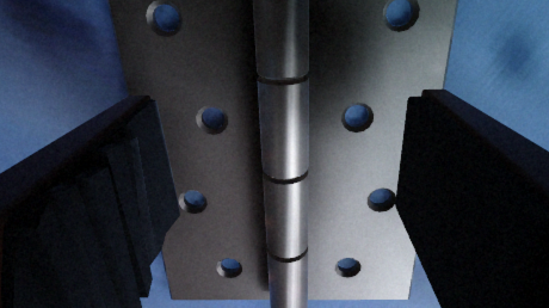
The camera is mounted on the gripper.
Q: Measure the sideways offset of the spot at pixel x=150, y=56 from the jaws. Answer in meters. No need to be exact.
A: left by 0.03 m
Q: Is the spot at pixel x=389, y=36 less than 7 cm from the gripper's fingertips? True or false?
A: true
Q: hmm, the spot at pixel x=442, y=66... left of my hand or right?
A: right
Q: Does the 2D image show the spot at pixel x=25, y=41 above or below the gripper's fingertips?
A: above
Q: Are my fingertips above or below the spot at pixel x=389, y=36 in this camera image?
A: below
